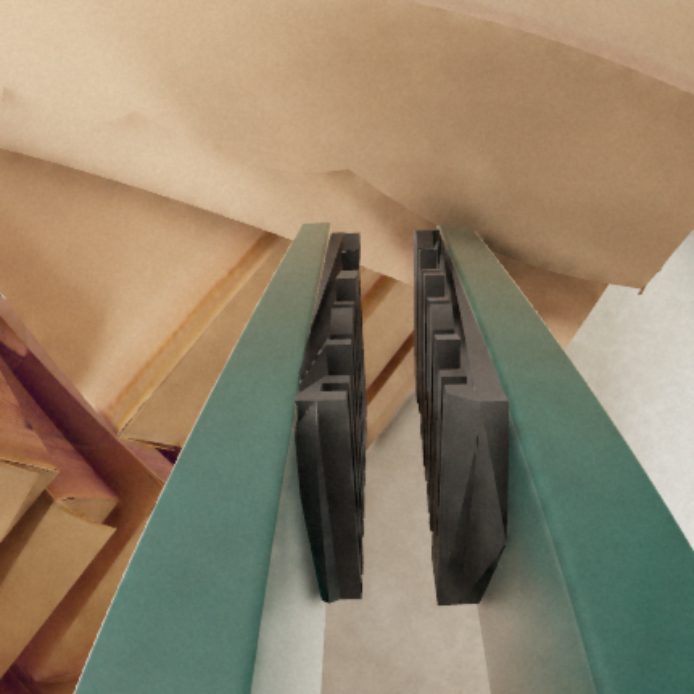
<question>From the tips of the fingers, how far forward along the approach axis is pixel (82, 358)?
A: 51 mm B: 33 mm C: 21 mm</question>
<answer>B</answer>
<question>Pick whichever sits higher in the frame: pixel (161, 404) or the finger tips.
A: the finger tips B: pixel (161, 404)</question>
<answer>A</answer>
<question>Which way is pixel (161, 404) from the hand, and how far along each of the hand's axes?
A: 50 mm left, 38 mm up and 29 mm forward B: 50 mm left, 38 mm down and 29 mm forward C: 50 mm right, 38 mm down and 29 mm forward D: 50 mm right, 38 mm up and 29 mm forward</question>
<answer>B</answer>
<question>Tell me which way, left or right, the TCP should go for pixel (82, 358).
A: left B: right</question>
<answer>A</answer>
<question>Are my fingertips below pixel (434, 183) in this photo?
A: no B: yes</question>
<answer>B</answer>
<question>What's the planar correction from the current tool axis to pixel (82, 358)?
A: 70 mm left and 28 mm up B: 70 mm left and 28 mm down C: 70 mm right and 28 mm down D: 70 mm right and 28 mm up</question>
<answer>B</answer>
